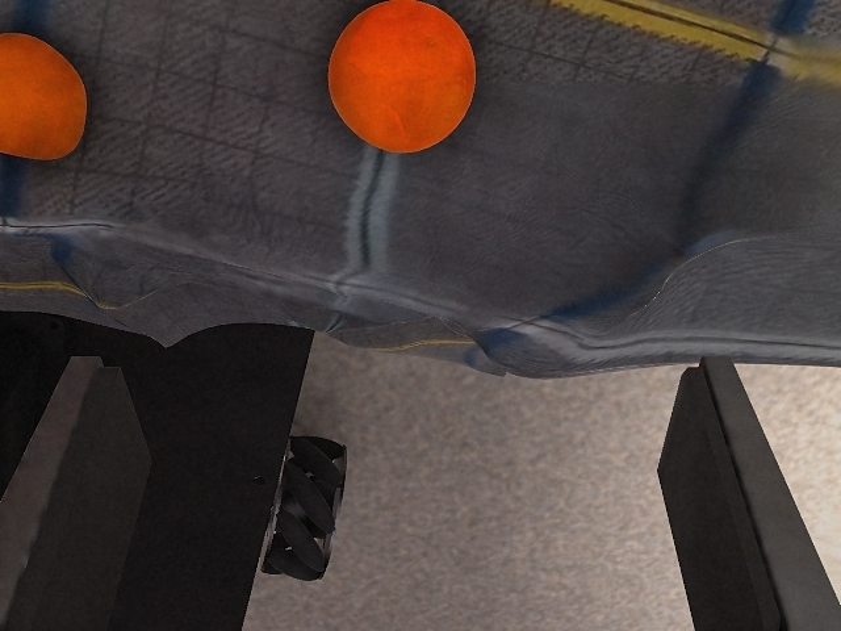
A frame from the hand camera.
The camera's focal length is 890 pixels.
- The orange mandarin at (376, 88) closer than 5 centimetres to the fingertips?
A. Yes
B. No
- B
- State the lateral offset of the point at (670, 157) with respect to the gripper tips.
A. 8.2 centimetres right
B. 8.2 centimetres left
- A
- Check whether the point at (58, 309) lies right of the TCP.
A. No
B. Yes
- A
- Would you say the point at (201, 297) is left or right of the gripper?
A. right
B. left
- B
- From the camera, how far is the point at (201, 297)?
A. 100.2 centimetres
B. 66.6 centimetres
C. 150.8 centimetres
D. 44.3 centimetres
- D
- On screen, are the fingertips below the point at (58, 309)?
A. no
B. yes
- B
